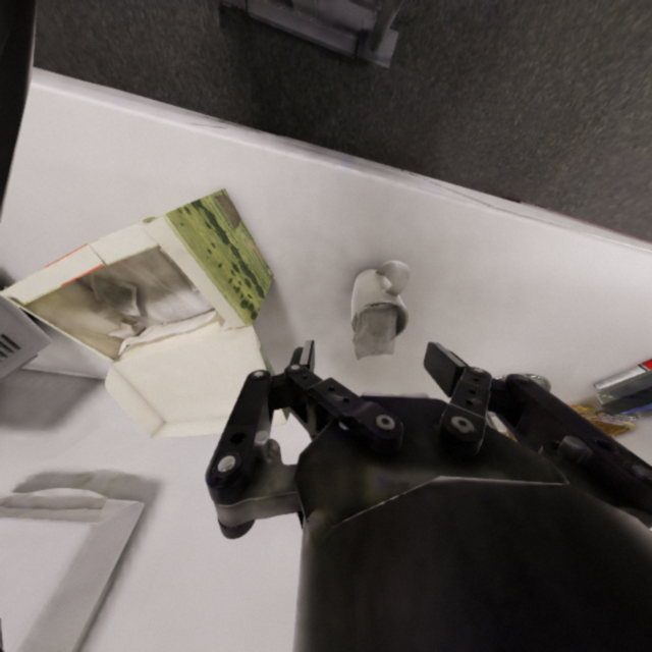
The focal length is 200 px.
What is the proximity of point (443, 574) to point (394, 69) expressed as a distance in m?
1.242

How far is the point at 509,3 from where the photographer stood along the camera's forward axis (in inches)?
25.82

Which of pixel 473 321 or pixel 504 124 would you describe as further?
pixel 504 124

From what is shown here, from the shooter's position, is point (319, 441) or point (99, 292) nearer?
point (319, 441)

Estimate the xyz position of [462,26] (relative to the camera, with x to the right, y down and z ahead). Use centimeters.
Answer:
(45.9, -101.0, 68.8)

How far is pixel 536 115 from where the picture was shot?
0.818m

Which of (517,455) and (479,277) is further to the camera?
(479,277)

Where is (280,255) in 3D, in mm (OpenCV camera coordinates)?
(-69, -108, 311)

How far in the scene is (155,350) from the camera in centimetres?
28.5

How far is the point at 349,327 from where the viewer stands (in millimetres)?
406

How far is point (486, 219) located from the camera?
0.270 metres

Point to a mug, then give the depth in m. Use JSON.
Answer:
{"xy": [376, 292], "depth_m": 0.251}

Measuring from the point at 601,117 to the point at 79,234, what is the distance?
1.706 metres

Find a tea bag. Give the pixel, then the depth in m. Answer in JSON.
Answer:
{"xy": [374, 319], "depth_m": 0.247}

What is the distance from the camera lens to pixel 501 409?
10.7 cm

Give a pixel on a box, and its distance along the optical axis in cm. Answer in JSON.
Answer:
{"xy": [193, 380], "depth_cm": 29.8}

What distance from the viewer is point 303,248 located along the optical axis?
0.993ft

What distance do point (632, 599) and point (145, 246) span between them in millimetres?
271

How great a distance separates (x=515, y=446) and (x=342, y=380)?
0.473 m

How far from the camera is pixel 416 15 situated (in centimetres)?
67.6
